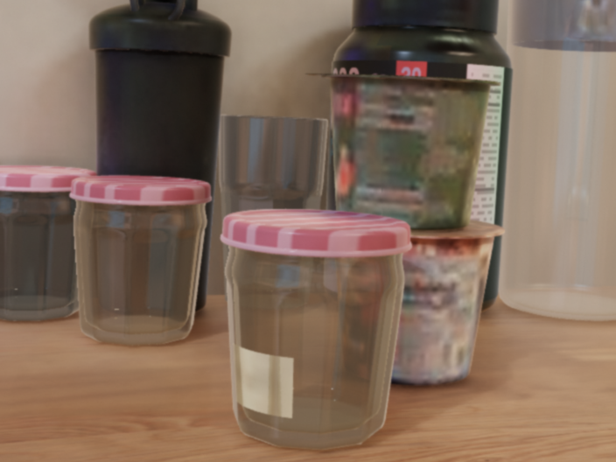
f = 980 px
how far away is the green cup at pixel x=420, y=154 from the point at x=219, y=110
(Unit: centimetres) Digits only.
21.1
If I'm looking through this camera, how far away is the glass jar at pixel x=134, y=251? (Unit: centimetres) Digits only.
56.2
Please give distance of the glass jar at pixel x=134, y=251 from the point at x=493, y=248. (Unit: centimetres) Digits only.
26.8
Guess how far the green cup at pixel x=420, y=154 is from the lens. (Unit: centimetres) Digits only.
49.5
